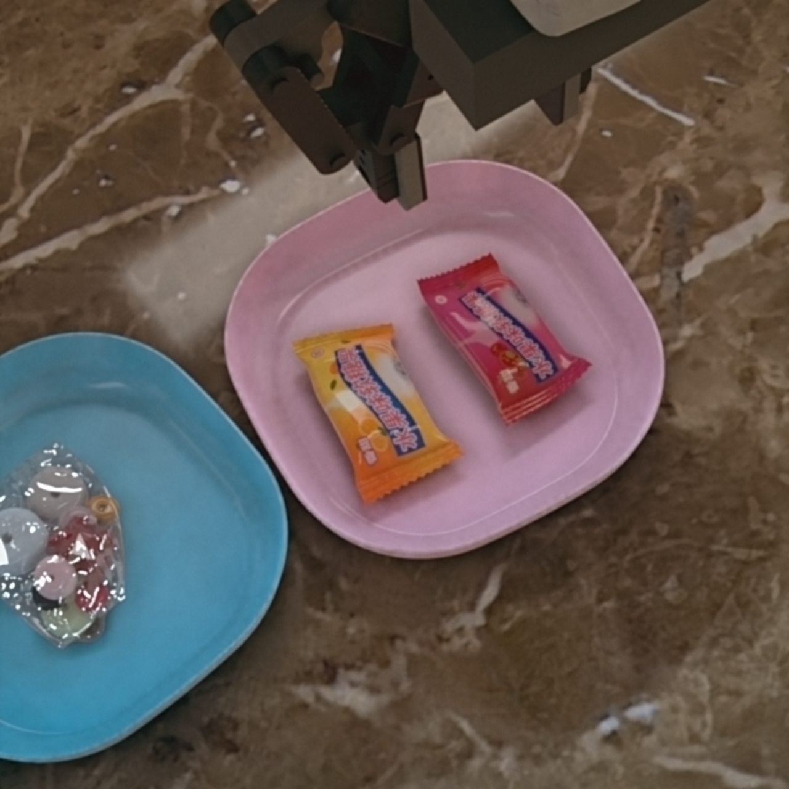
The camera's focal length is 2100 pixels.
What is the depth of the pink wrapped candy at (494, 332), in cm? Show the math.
True size: about 3.0 cm
Edge pixels: (462, 355), (533, 306)
Apparent size = sqrt((533 - 462)^2 + (355 - 306)^2) = 86 px
Distance from the camera = focal length * true size / apparent size = 2100 * 3.0 / 86 = 73.3 cm
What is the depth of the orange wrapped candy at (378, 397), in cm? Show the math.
True size: about 3.0 cm
Edge pixels: (331, 422), (411, 381)
Apparent size = sqrt((411 - 331)^2 + (422 - 381)^2) = 90 px
Distance from the camera = focal length * true size / apparent size = 2100 * 3.0 / 90 = 70.0 cm
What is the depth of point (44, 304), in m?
0.73
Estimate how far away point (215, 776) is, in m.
0.66
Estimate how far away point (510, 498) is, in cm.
68.8
